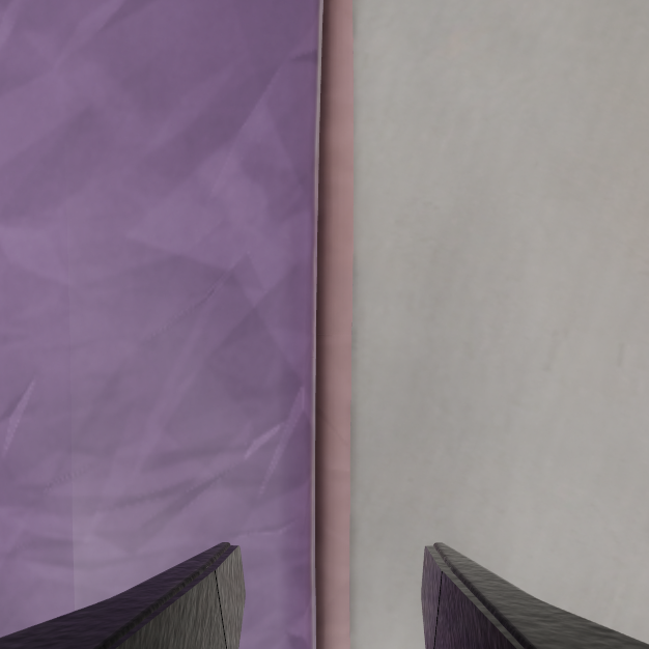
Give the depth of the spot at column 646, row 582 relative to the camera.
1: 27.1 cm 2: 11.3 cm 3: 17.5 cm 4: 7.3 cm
3
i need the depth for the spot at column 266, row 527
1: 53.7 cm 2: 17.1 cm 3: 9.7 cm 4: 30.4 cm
2
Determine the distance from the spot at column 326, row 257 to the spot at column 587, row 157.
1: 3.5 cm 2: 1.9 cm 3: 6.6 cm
3
